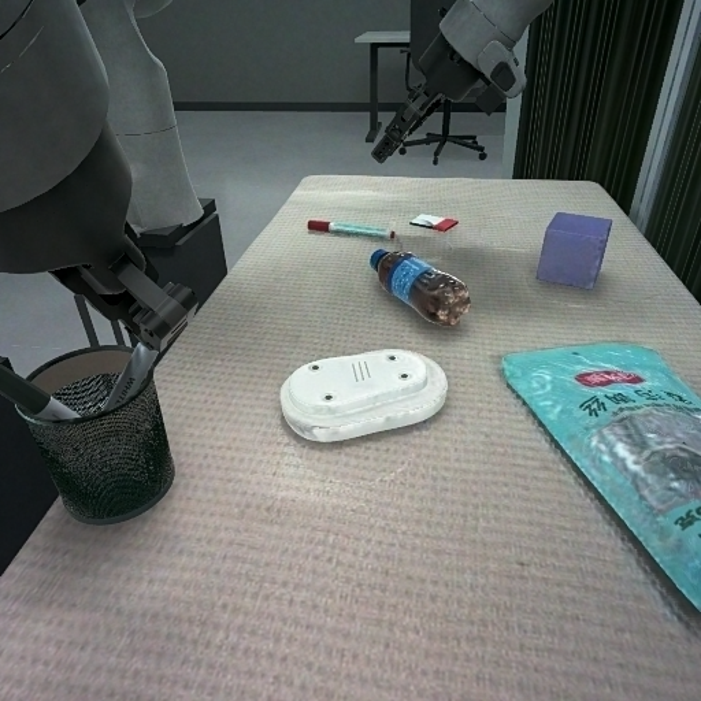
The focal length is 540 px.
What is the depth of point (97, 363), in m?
0.413
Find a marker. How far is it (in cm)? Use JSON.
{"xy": [388, 234], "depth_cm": 81.5}
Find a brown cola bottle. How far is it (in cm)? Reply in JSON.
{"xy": [407, 277], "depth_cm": 61.7}
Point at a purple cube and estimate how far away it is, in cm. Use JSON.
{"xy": [566, 263], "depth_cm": 67.3}
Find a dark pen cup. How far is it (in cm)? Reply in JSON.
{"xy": [82, 501], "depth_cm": 37.9}
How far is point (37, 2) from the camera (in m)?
0.133
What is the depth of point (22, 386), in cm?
33.9
